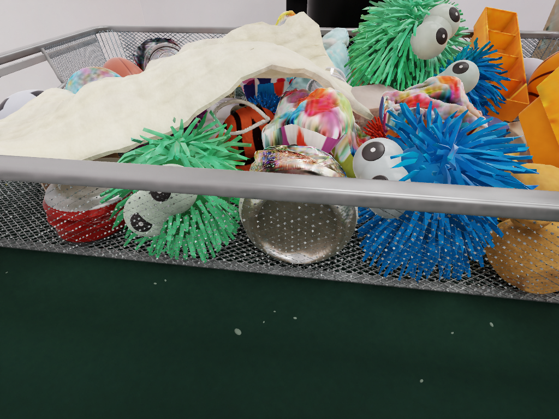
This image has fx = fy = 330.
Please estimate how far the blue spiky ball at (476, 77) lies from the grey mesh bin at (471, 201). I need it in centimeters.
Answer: 17.0
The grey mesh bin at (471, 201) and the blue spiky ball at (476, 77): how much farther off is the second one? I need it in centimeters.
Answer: 12.2
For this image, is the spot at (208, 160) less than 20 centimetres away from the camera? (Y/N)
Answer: Y
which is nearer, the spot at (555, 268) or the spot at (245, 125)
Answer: spot at (555, 268)
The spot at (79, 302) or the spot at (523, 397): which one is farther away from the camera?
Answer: spot at (79, 302)
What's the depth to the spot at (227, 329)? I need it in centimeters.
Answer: 15.4
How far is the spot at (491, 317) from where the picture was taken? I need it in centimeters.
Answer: 15.8
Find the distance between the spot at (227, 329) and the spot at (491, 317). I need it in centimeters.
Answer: 12.7
